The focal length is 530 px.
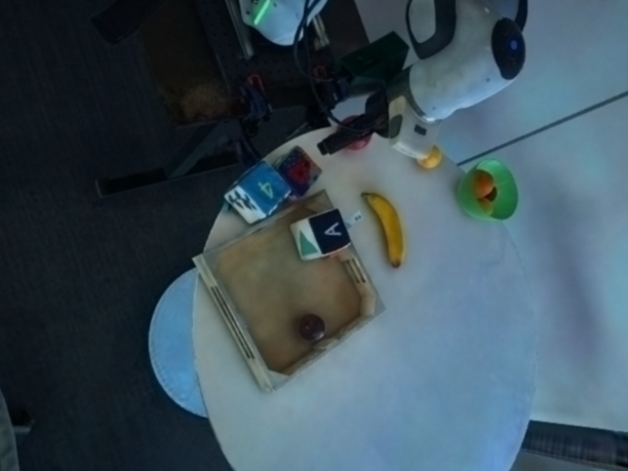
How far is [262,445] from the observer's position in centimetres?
95.8

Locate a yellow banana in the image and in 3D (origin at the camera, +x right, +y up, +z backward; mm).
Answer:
(382, 202), at (150, 72, -1166)

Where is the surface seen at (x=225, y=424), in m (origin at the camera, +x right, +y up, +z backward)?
(-0.159, -0.338, -0.932)

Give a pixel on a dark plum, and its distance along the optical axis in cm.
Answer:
(307, 331), 100.0 cm

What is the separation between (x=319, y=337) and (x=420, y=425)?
0.336 metres

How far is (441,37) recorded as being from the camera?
2.185 ft

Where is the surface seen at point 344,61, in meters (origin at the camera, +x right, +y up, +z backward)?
(0.041, 0.241, -0.732)

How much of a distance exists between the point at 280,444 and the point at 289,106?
73.2 cm

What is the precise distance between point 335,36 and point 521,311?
848 mm

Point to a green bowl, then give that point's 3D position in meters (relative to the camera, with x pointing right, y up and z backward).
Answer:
(468,196), at (0.366, 0.092, -1.267)

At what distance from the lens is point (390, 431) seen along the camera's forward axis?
43.48 inches

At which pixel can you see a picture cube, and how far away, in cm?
[296, 178], 101.1 cm

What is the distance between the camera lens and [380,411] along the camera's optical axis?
1101 millimetres

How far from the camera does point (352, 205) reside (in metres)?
1.168

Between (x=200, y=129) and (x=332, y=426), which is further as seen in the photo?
(x=200, y=129)

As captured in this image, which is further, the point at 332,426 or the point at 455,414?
the point at 455,414

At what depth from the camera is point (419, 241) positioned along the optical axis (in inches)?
49.06

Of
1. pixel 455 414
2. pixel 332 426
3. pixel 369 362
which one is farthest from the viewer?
pixel 455 414

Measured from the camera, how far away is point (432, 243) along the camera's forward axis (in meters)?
1.266

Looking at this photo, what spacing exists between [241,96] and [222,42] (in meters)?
0.124

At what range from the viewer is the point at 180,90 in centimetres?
108.4
